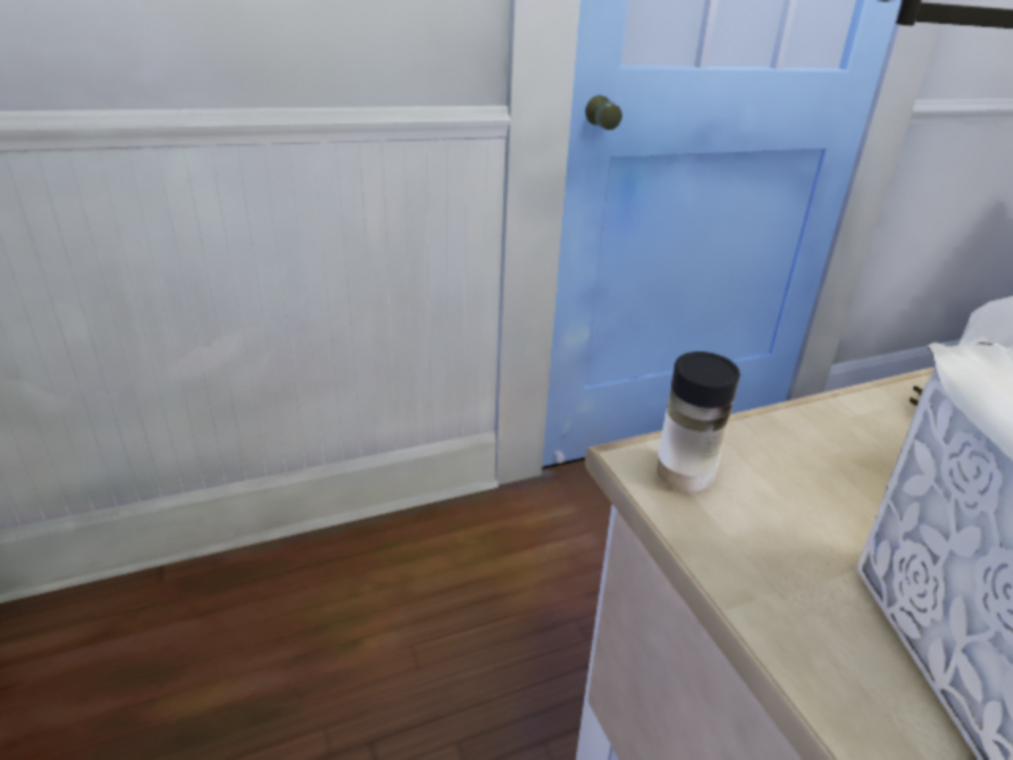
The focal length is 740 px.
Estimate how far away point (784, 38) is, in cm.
160.2
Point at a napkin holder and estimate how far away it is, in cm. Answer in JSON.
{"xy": [966, 540], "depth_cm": 39.4}
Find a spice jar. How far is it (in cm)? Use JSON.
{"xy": [686, 464], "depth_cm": 54.2}
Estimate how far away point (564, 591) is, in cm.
162.3
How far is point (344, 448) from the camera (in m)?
1.666
